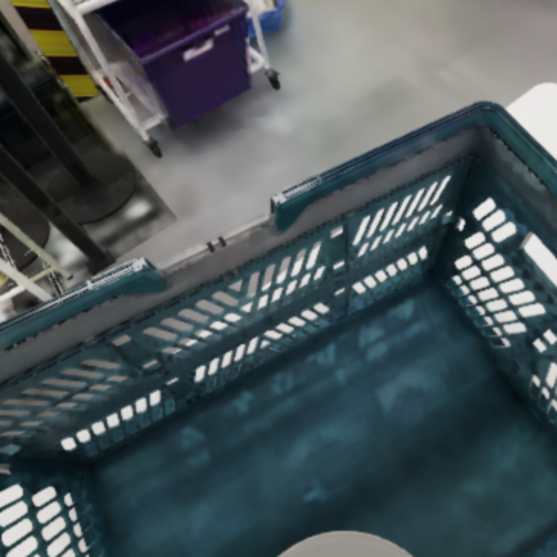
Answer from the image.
the dark grey post seen at (106, 179) vs point (504, 469) farther	The dark grey post seen at (106, 179)
camera distance difference the dark teal basket seen at (404, 430) vs point (364, 241)	74 mm
point (361, 458) depth	439 mm
camera proximity point (231, 418) vs point (175, 71)	Point (231, 418)
direct distance the dark grey post seen at (106, 179)–point (361, 458)	1461 mm
